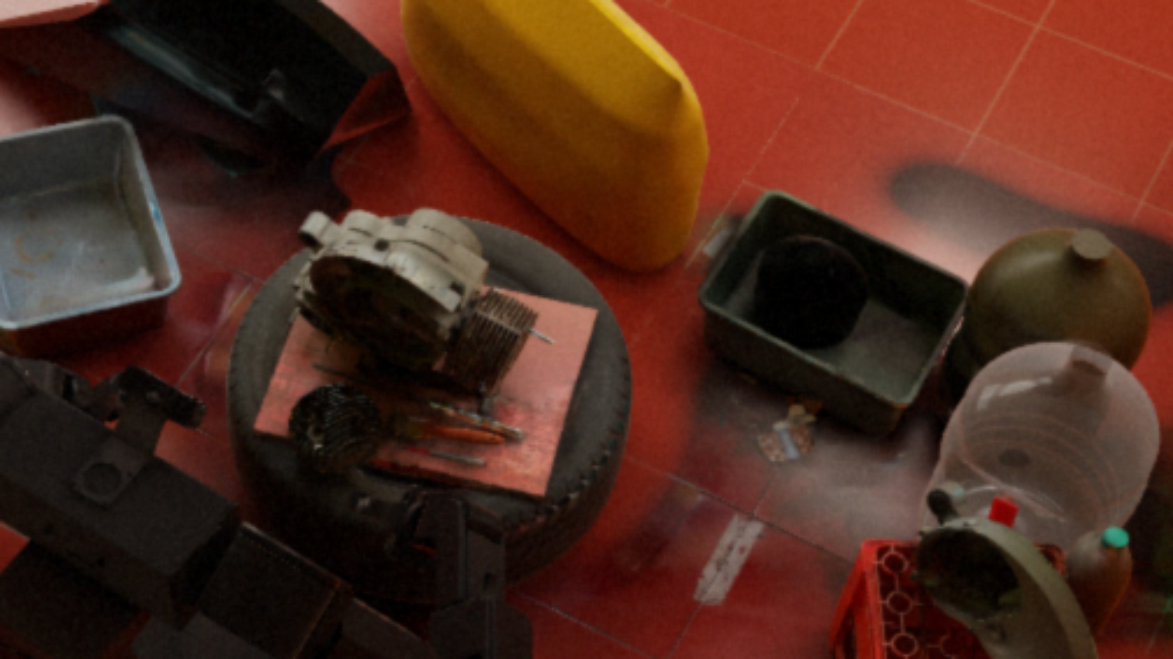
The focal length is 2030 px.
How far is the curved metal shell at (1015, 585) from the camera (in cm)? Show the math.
Actual span ≈ 14.3 cm
Edge pixels: (970, 633), (1043, 556)
Span in the image = sqrt((1043 - 970)^2 + (633 - 556)^2) = 106 px
Distance from the camera = focal length * actual span / span in the image = 2030 * 14.3 / 106 = 273.9 cm
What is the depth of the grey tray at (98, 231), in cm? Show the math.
Actual span ≈ 37.5 cm
Edge pixels: (37, 128), (97, 344)
Span in the image = sqrt((97 - 37)^2 + (344 - 128)^2) = 224 px
Distance from the camera = focal length * actual span / span in the image = 2030 * 37.5 / 224 = 339.8 cm
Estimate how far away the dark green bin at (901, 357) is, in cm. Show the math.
Actual span ≈ 37.8 cm
Edge pixels: (721, 253), (934, 365)
Span in the image = sqrt((934 - 721)^2 + (365 - 253)^2) = 241 px
Distance from the camera = focal length * actual span / span in the image = 2030 * 37.8 / 241 = 318.4 cm
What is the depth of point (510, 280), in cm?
311.6
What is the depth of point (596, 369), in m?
3.01
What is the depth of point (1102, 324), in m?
2.90
